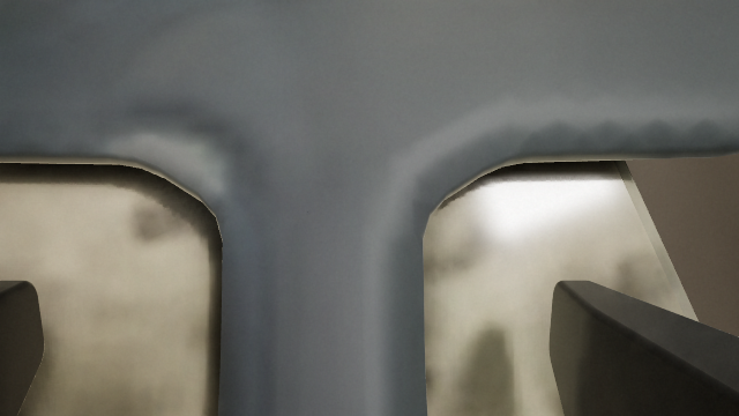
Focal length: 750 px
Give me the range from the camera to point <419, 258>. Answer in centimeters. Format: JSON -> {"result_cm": 10.0}
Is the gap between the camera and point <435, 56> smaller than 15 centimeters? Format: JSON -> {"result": true}
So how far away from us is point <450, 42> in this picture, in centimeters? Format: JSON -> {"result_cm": 10.7}
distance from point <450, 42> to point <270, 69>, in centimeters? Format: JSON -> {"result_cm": 2.6}
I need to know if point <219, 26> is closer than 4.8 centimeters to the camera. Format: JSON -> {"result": false}
